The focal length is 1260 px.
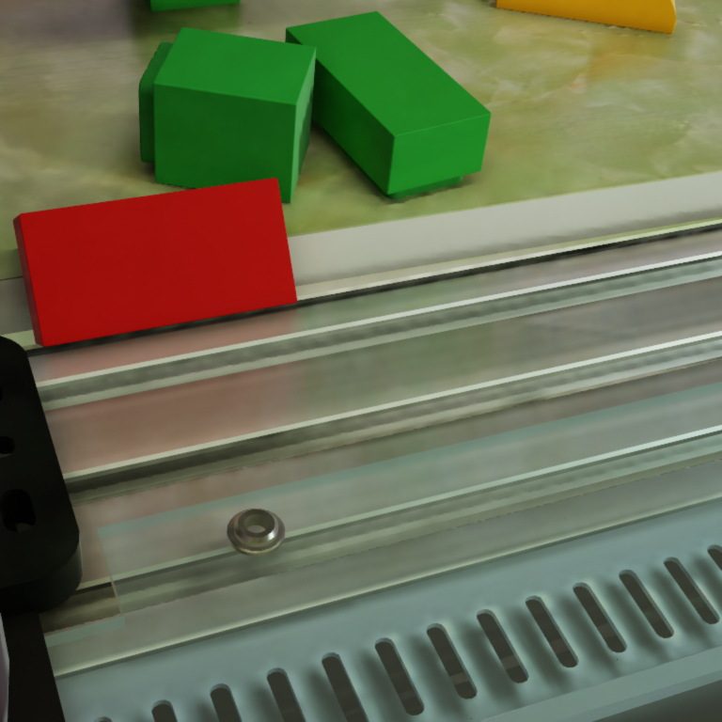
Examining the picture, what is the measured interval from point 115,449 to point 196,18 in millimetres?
200

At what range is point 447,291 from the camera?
331mm

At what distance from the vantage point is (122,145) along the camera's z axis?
1.198ft

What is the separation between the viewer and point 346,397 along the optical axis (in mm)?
298

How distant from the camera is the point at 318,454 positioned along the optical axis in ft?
0.930

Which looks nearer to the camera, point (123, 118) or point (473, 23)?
point (123, 118)

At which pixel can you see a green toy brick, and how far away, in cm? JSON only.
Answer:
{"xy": [445, 130], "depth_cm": 34.4}

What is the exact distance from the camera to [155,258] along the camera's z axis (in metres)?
0.307

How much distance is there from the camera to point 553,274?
341mm

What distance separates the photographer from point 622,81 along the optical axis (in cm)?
42.0

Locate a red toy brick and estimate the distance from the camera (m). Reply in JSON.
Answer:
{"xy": [106, 248], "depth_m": 0.303}

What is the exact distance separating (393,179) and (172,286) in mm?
74

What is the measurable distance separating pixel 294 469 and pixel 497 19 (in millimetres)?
229

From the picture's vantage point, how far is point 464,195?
1.188 ft

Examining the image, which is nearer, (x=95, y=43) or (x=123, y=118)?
(x=123, y=118)

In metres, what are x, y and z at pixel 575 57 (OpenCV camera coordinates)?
(0.073, -0.104, 0.429)

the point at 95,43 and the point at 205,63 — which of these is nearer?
the point at 205,63

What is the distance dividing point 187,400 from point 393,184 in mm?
94

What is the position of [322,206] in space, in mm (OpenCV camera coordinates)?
(-11, -43, 352)
